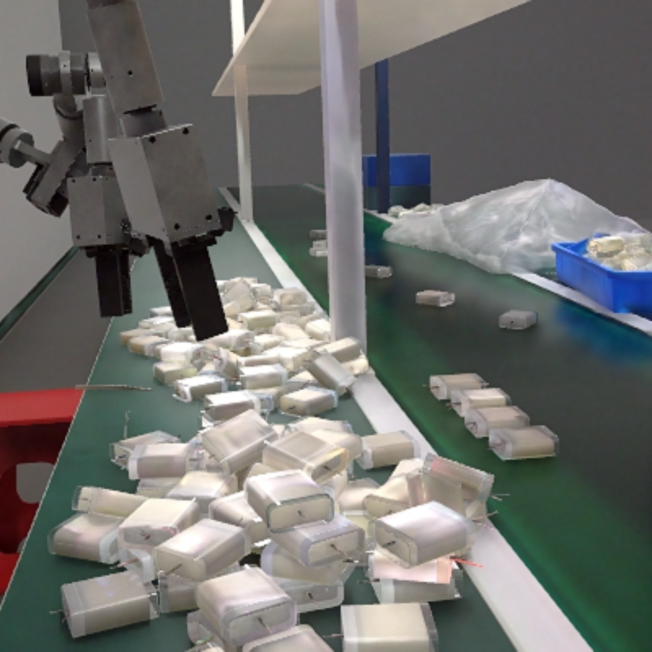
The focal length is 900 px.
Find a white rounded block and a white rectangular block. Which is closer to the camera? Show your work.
White rounded block: at (290, 509), depth ≈ 53.6 cm
White rectangular block: at (189, 387), depth ≈ 98.1 cm
Depths: 53.6 < 98.1
Closer to the camera: white rounded block
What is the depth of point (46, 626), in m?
0.538
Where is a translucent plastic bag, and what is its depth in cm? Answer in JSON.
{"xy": [458, 230], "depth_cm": 211.2}
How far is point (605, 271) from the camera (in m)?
1.365
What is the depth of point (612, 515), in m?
0.666
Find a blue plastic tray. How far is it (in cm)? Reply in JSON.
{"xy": [579, 271], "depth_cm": 153.4}
